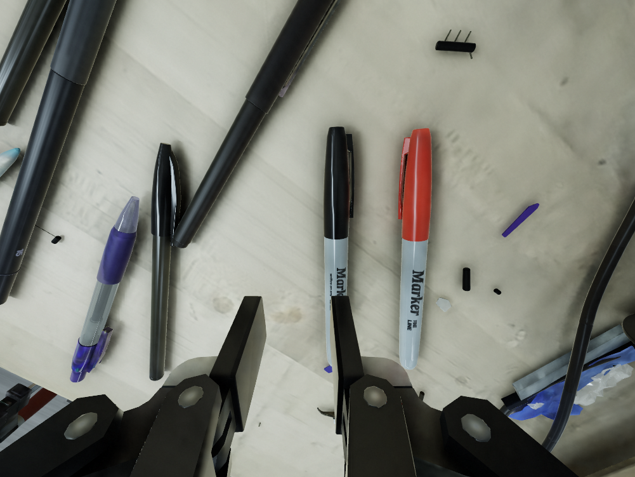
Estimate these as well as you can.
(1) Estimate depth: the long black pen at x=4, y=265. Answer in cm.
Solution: The depth is 13.5 centimetres.
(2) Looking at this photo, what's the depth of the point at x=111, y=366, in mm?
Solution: Roughly 172 millimetres from the viewpoint.
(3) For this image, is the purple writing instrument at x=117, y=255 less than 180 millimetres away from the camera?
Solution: Yes
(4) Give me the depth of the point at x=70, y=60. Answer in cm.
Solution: Depth: 10.1 centimetres.
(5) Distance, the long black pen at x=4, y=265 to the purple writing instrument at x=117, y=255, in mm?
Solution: I'd say 65 millimetres.
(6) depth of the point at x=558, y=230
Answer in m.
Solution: I'd estimate 0.133 metres.
